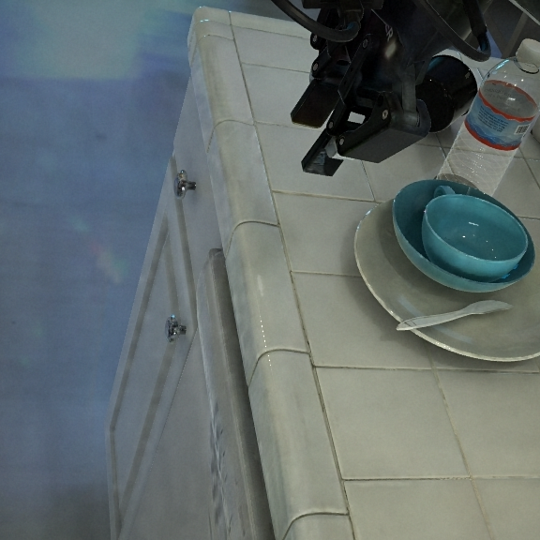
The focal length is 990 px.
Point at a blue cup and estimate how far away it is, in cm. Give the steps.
Location: (488, 241)
Opposite edges: (422, 221), (523, 254)
Apparent span = sqrt((523 - 422)^2 + (254 - 221)^2) = 106 px
True span ≈ 9.8 cm
Distance = focal length * true span / apparent span = 990 * 9.8 / 106 = 91.5 cm
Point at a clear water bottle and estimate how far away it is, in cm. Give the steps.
Location: (512, 82)
Opposite edges: (468, 111), (524, 135)
Apparent span = sqrt((524 - 468)^2 + (135 - 111)^2) = 61 px
True span ≈ 6.1 cm
Distance = focal length * true span / apparent span = 990 * 6.1 / 61 = 99.0 cm
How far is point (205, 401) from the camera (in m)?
1.01
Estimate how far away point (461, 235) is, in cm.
97.3
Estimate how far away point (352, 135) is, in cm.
56.6
